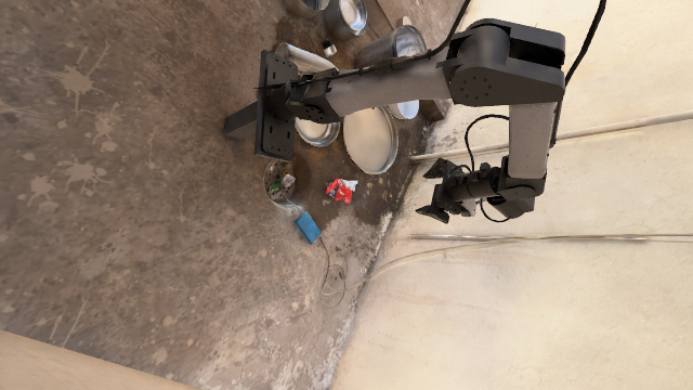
camera range to the blue rectangular block at (308, 228):
893 mm.
the white wall pipe at (590, 132) camera range:
863 mm.
the white wall pipe at (590, 132) → the red snack wrapper at (341, 186) length:
732 mm.
3D distance between the surface at (530, 349) and the blue rectangular block at (308, 228):
606 mm.
range the round steel food tin at (337, 25) to the surface at (480, 242):
780 mm.
the surface at (514, 372) depth estimate:
659 mm.
further back: the surface at (415, 346) or the red snack wrapper at (341, 186):
The red snack wrapper at (341, 186).
